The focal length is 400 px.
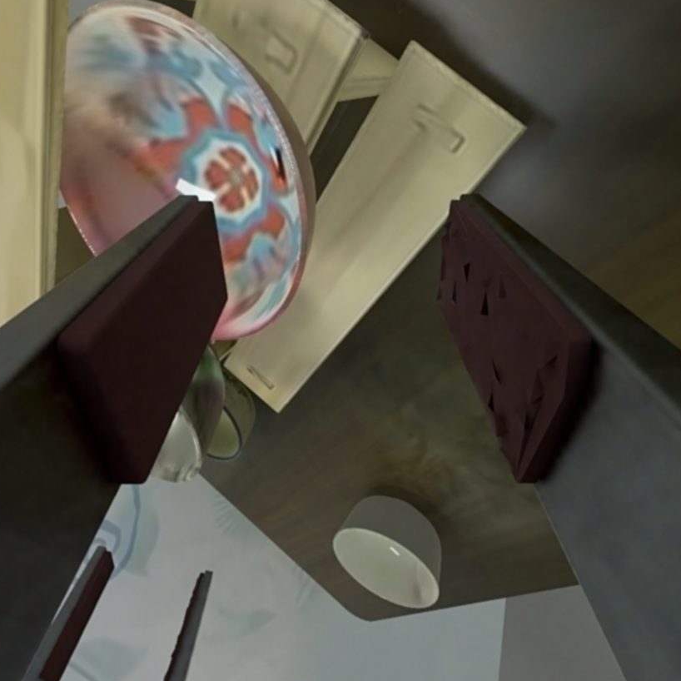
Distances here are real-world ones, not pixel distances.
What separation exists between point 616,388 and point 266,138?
148 mm

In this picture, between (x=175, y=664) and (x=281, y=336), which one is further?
(x=281, y=336)

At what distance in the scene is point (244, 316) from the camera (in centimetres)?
16.6

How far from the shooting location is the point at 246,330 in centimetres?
15.7

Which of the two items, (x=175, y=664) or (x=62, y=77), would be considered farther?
(x=175, y=664)

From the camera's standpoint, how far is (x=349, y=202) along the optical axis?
224 millimetres

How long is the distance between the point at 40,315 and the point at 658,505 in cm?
5.4

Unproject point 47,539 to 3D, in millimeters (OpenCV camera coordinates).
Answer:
(-26, 17, 37)

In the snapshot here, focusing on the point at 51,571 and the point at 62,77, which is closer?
the point at 51,571

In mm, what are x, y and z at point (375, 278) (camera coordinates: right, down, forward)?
(21, -42, 246)

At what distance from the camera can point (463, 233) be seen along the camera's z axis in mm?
62

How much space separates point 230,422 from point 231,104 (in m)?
0.400

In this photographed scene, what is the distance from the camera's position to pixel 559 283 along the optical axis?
0.043m

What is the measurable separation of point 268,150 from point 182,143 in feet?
0.149

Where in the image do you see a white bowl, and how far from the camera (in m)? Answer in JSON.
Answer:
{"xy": [395, 557], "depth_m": 0.471}

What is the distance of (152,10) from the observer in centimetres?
9.8

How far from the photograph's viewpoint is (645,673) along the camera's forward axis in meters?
0.034

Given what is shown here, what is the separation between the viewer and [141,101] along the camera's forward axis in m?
0.148
